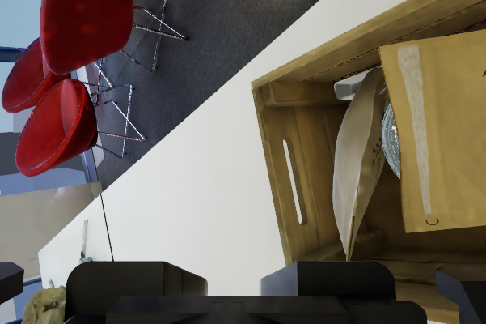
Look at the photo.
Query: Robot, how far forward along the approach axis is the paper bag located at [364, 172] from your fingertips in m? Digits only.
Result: 0.106
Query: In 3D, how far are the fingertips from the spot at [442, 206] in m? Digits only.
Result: 0.151
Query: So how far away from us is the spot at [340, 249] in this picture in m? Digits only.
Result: 0.365
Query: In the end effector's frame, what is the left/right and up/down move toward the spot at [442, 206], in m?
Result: right: 0.135; up: 0.034
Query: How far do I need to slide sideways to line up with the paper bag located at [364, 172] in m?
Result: right: 0.103
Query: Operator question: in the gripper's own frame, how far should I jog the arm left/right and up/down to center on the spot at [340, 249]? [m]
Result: right: 0.107; down: 0.020
